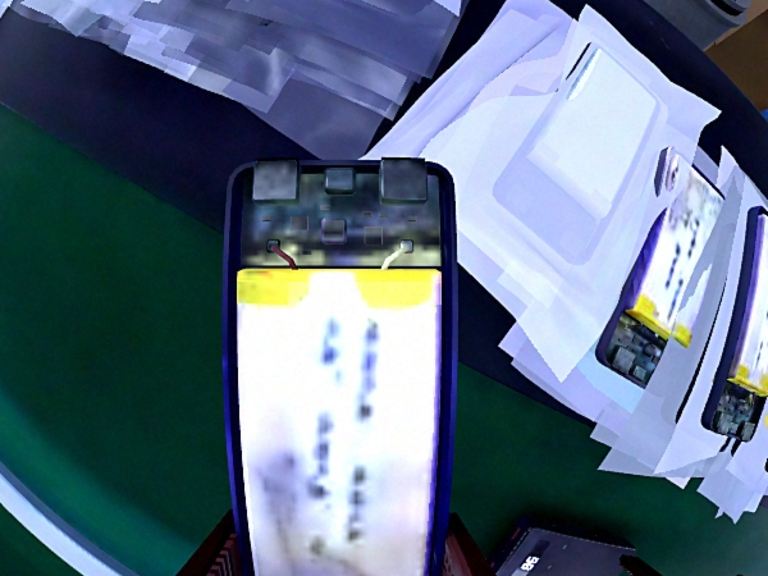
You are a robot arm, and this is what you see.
How far away along the pointing direction is the white sheet at (x=531, y=223) from the gripper fingertips (millimeters)? Format: JSON Answer: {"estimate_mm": 56}
Work out how far left or right the white sheet at (x=531, y=223) is from the claw. (in millimeters) Format: JSON Positive means right. Answer: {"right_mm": 90}
Up or down in the image to point at the white sheet at (x=531, y=223)? Format: JSON Answer: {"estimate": "up"}
